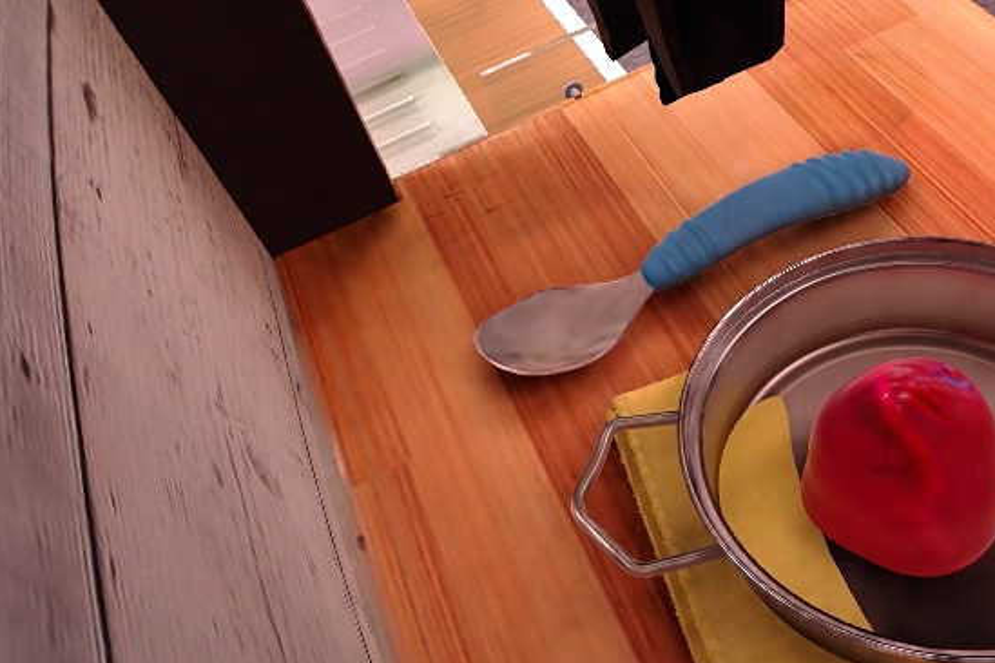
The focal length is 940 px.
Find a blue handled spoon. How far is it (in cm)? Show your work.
Position in the image: (584, 312)
Edges: (492, 364), (894, 157)
Apparent size = sqrt((894 - 492)**2 + (364 - 157)**2) = 452 px
Physical size ~ 12.9 cm
Distance from the camera = focal length * physical size / apparent size = 940 * 12.9 / 452 = 26.8 cm
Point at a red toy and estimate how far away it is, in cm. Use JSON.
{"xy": [932, 511], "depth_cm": 18.2}
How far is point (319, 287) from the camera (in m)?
0.301
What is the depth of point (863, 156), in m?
0.270
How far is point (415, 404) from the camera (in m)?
0.265
